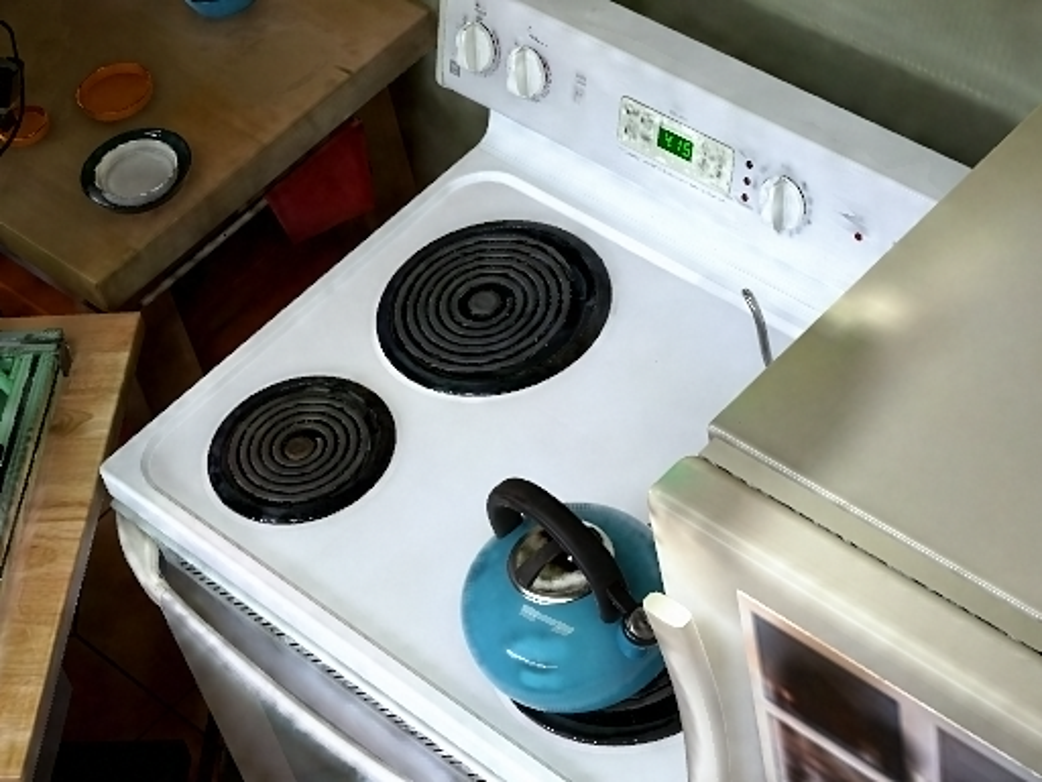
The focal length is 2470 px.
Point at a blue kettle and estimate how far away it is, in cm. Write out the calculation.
Pixel: (554, 675)
Edges: (539, 710), (598, 503)
Size in the image = √((598 - 539)² + (710 - 503)²) = 215 px
Actual size ≈ 19.3 cm
Depth = focal length · actual size / size in the image = 2470 · 19.3 / 215 = 221.7 cm
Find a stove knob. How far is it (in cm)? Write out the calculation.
Pixel: (526, 80)
Edges: (527, 47), (527, 97)
Size in the image = 97 - 47 = 50 px
Actual size ≈ 5.1 cm
Depth = focal length · actual size / size in the image = 2470 · 5.1 / 50 = 251.9 cm
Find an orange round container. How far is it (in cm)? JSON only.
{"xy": [129, 96], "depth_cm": 286.8}
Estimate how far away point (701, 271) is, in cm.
252.4
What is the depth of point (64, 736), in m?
3.39
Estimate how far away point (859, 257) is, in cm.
228.6
